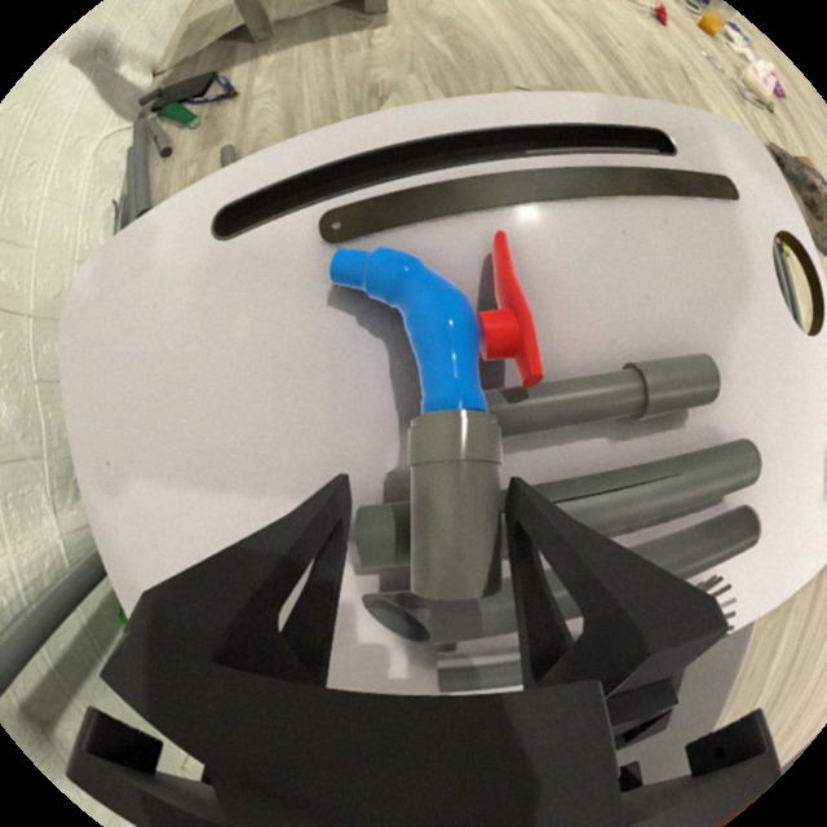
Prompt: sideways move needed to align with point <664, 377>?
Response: 4.1 in to the right.

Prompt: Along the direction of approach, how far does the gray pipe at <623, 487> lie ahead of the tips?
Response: 0.5 in.

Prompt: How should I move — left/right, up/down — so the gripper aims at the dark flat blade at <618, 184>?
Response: 4.2 in to the right / 4.6 in up.

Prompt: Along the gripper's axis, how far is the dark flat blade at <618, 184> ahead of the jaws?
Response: 4.4 in.

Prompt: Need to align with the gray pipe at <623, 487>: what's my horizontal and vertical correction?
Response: 3.3 in to the right / 0.5 in down.

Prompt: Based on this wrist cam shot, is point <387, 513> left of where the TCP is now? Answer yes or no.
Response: Yes.

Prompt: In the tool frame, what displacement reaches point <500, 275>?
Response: 1.1 in to the right / 2.4 in up / 2.2 in forward.

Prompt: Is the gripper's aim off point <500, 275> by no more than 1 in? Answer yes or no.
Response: No.

